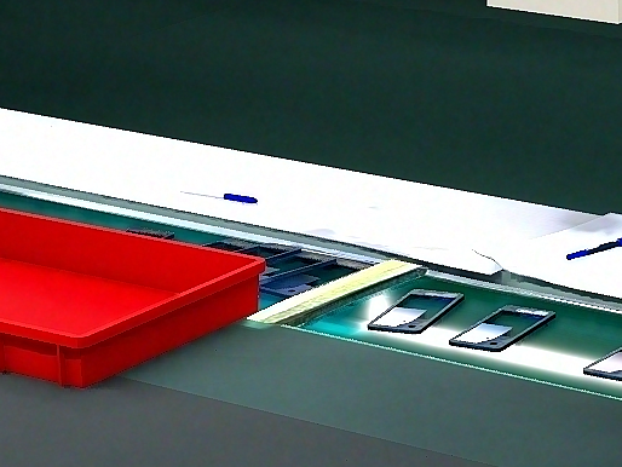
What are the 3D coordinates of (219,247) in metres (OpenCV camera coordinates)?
(-0.130, 0.020, 4.748)

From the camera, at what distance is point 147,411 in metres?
4.05

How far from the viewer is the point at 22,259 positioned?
4.65 metres

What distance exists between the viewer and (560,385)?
409.5 centimetres

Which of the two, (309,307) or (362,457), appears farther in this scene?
(309,307)

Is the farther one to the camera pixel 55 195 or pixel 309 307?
pixel 55 195

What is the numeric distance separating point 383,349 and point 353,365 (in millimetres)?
72

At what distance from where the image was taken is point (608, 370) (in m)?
4.16

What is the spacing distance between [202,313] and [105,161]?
86.6cm

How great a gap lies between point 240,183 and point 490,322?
0.72 metres

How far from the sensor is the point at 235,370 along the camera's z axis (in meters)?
4.18

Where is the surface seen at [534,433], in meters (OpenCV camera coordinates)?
(0.263, 0.236, 3.927)

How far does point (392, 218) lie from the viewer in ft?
15.68

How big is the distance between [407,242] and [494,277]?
178 mm

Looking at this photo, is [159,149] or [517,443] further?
[159,149]

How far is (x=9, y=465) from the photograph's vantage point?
389.5 cm

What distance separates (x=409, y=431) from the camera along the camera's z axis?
3.95 meters

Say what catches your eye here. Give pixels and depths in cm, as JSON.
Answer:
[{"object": "red tray", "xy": [5, 263], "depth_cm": 464.8}]
